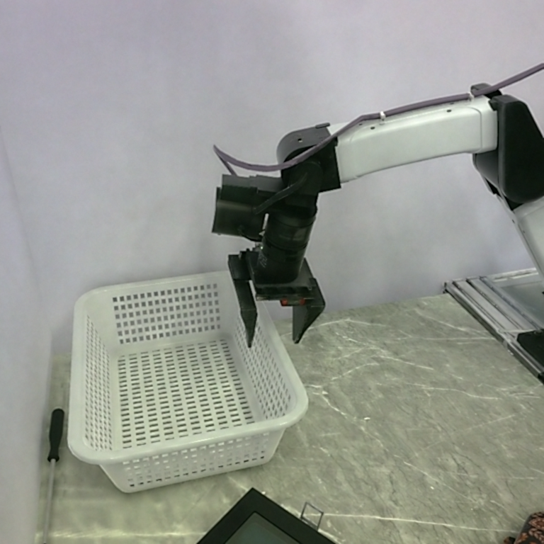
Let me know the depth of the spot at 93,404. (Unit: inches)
About 27.3 inches.

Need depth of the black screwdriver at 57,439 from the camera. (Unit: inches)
About 28.3 inches.

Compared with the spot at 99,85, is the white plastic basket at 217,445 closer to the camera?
Yes.

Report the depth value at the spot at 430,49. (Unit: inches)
About 33.8 inches.

